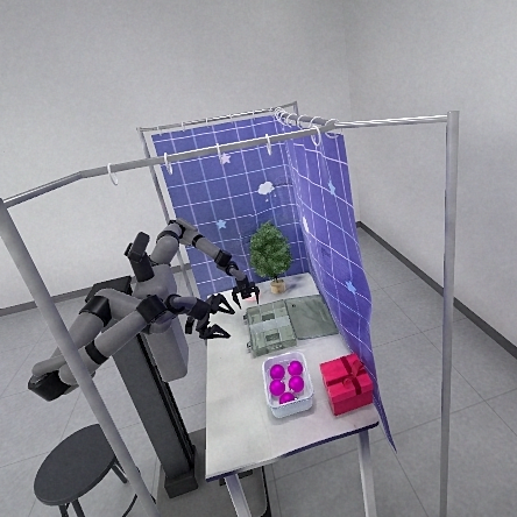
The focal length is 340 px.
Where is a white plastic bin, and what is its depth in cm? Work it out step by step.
Pixel: (268, 363)
Edge pixels: (278, 355), (295, 413)
Apparent size = √((295 - 278)² + (413 - 355)²) = 60 px
True size ≈ 22.0 cm
Distance from the camera = focal length × true size / apparent size = 340 × 22.0 / 60 = 124.7 cm
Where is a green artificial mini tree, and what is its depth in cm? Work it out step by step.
Pixel: (268, 238)
Edge pixels: (250, 256), (292, 256)
Apparent size = 292 - 250 = 42 px
True size ≈ 21.7 cm
Distance from the camera = focal length × true size / apparent size = 340 × 21.7 / 42 = 175.7 cm
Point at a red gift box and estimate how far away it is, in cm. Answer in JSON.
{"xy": [347, 405], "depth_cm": 111.8}
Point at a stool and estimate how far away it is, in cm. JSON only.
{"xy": [89, 454], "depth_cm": 142.6}
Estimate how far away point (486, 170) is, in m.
2.009
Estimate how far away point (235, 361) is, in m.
1.411
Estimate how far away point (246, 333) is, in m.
1.563
